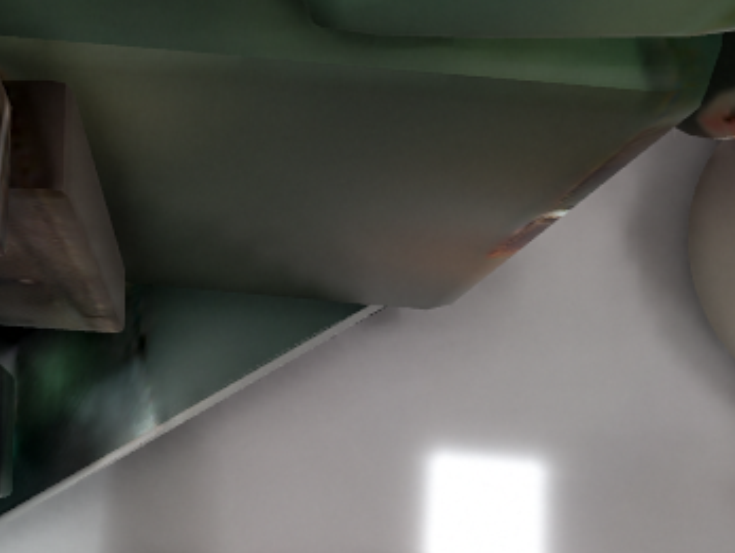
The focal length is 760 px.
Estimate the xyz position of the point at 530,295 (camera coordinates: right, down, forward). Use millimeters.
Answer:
(43, 7, 232)

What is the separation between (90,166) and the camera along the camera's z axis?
0.115 m

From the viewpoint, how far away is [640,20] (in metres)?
0.095

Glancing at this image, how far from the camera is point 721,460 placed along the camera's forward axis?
0.751ft

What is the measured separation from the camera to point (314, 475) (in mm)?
205

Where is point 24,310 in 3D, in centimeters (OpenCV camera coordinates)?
(-7.4, 0.7, 15.5)

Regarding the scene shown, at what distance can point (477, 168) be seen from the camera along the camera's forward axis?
122 mm

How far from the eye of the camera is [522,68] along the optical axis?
102 mm

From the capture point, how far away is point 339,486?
205mm

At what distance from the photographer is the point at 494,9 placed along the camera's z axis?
0.093 meters

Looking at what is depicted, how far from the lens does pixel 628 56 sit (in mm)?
104
